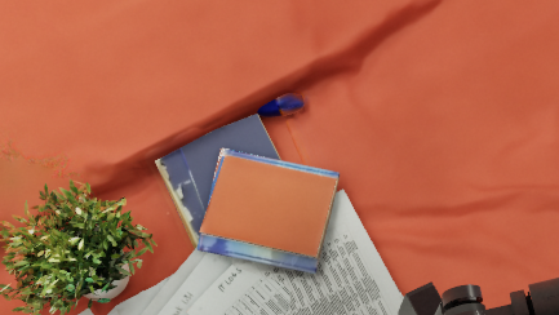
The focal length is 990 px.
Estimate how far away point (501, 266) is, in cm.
162.8
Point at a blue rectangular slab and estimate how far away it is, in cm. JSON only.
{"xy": [233, 251], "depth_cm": 159.4}
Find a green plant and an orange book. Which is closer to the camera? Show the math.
Green plant: at (70, 266), depth: about 144.5 cm
Orange book: at (267, 218), depth: about 161.4 cm
Comparison: 144.5 < 161.4
Closer to the camera: green plant
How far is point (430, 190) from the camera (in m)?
1.69
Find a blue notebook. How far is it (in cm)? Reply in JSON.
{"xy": [198, 165], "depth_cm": 166.7}
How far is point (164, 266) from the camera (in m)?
1.63
